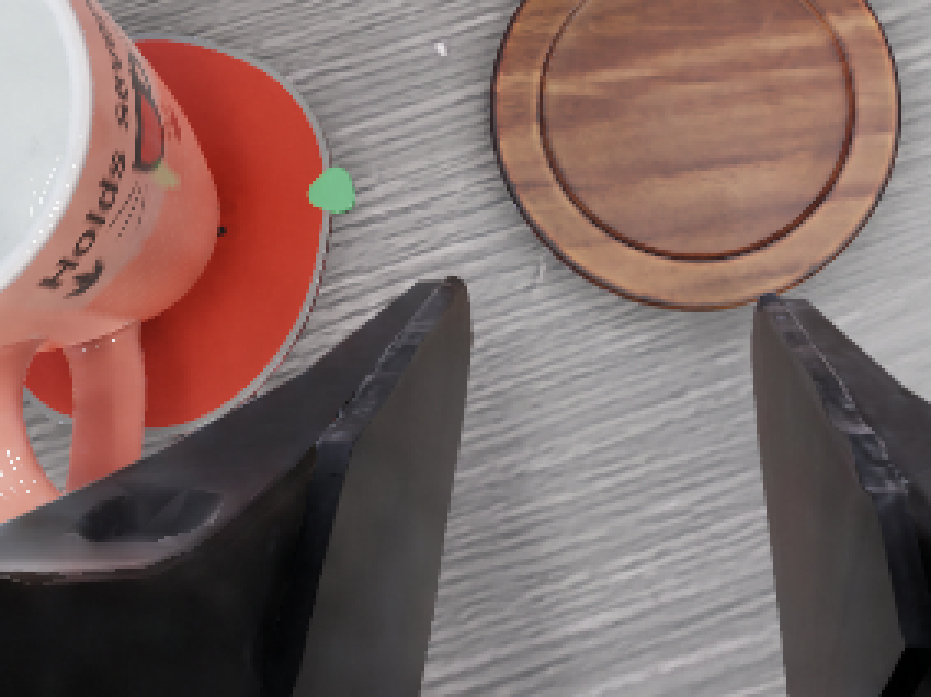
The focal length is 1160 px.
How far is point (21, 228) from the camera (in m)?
0.247
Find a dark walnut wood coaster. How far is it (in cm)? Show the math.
Location: (623, 113)
Edges: (490, 111), (901, 111)
Size in pixels = 901 - 490 = 411 px
Real size: about 9.0 cm
Distance from the camera = focal length * real size / size in pixels = 1160 * 9.0 / 411 = 25.4 cm
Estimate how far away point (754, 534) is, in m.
0.246
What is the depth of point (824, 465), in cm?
10.3
